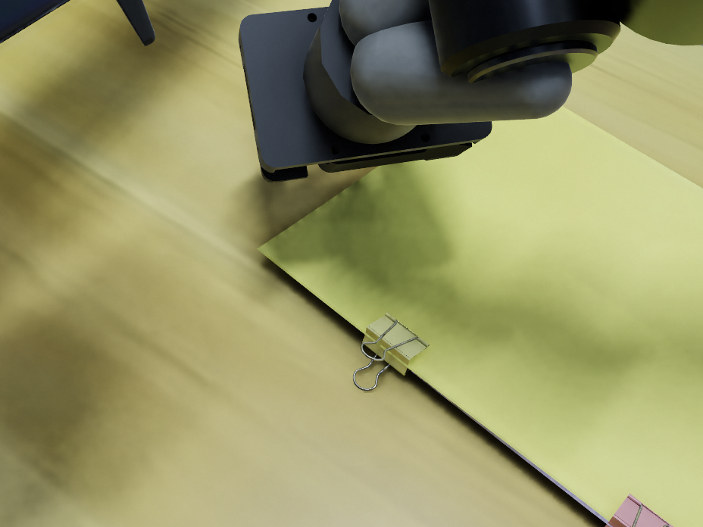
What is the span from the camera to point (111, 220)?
0.457 m

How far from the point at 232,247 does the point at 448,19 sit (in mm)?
211

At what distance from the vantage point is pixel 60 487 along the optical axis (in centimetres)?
36.7

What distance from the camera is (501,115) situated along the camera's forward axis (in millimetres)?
288

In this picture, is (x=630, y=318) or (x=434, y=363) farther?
(x=630, y=318)

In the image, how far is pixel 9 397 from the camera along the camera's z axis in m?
0.391

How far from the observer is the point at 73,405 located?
0.390m

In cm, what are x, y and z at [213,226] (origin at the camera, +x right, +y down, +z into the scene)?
(-7.2, -2.0, 45.9)

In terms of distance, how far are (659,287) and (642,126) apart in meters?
0.126

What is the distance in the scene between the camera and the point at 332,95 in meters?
0.335

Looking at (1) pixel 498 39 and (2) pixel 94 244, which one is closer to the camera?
(1) pixel 498 39

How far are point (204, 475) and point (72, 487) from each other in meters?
0.054

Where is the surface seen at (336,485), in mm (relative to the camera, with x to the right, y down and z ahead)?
(-6, 95, 374)

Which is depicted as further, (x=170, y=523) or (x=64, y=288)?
(x=64, y=288)

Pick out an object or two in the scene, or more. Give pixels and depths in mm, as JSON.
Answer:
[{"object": "pale yellow binder clip", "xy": [398, 346], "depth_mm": 398}]

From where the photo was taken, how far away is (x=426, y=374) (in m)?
0.396

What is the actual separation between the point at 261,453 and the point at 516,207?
0.638 feet

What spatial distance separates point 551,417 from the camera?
388 millimetres
